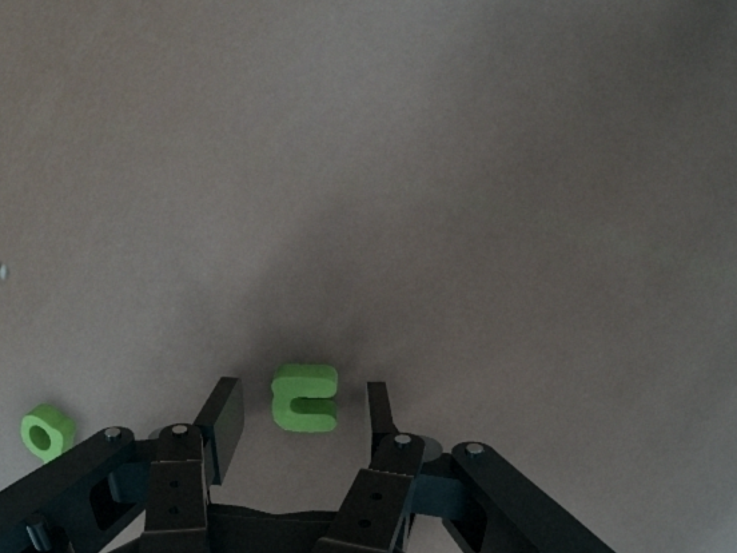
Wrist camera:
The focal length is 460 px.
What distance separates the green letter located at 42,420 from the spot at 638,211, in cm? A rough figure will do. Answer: ~26 centimeters
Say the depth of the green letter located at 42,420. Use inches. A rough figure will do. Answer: ~6 inches
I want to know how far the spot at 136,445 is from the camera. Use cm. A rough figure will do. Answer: ~11 centimeters
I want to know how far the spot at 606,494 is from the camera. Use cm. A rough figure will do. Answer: ~19 centimeters
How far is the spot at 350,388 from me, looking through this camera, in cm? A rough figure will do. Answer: ~17 centimeters
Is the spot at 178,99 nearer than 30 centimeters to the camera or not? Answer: yes
